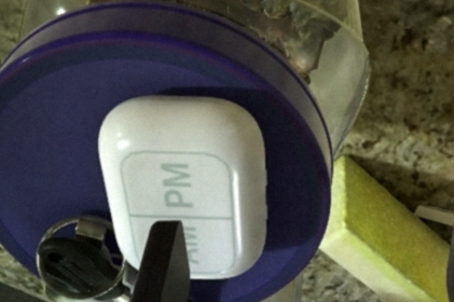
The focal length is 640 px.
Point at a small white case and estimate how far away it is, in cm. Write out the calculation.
Location: (207, 140)
Endpoints: (105, 187), (265, 187)
Span in pixels = 265 − 105 = 160 px
Actual span ≈ 4.3 cm
Depth = focal length × actual span / span in pixels = 640 × 4.3 / 160 = 17.2 cm
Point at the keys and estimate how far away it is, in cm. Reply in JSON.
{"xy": [80, 260], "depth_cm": 19.9}
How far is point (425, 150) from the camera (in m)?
0.399
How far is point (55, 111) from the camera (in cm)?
18.3
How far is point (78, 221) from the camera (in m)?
0.199
